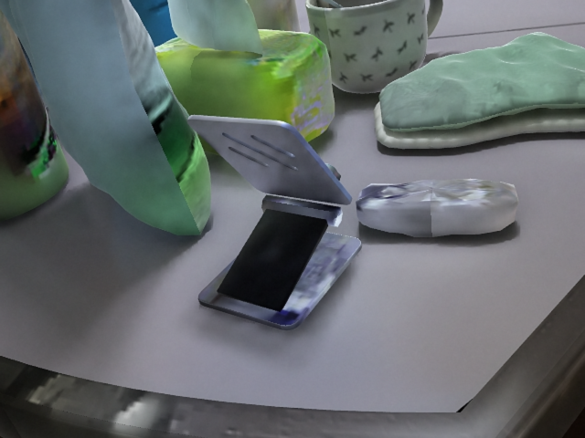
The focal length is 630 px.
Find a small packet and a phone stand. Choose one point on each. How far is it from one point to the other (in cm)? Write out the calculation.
Small packet: at (429, 215), depth ≈ 29.7 cm
Phone stand: at (281, 275), depth ≈ 28.2 cm
Gap across the image ≈ 7.4 cm
Depth gap = 29.7 - 28.2 = 1.5 cm
Distance = √(gap across the image² + depth gap²) = √(7.4² + 1.5²) = 7.6 cm
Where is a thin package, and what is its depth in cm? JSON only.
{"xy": [151, 170], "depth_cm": 31.4}
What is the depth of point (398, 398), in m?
0.226
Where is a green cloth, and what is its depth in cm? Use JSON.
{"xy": [460, 115], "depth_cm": 36.4}
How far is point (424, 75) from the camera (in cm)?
41.7
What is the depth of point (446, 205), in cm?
29.2
